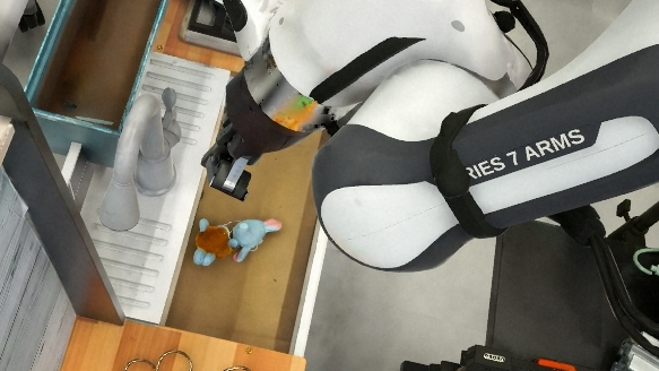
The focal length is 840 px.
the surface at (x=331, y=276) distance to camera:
155.5 centimetres
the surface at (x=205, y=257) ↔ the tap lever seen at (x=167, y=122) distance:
18.0 centimetres
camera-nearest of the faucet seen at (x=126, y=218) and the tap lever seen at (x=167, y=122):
the faucet
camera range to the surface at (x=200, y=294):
102.2 centimetres
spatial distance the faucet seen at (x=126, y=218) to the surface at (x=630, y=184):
51.4 centimetres
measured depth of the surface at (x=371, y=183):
46.3 centimetres
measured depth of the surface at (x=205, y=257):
100.5 centimetres
